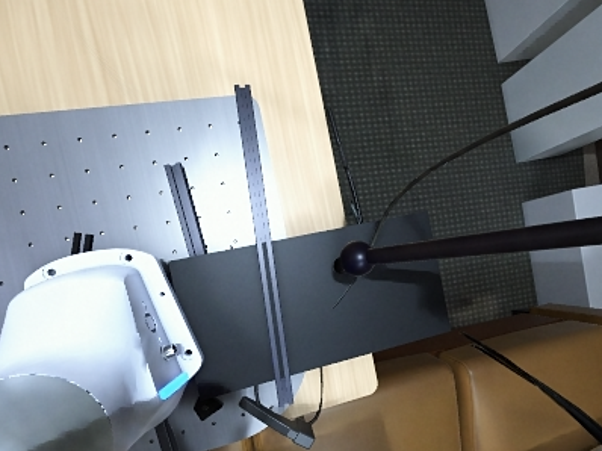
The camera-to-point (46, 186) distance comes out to 15.2 inches.
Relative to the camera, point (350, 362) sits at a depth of 15.9 inches.
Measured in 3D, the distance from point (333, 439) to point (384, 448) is 5.6 inches.
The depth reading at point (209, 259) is 14.3 inches.
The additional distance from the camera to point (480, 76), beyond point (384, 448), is 30.7 inches.
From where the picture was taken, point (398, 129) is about 52.2 inches away.
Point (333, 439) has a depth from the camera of 24.9 inches.
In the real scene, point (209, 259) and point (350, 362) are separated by 10.1 inches, point to point.
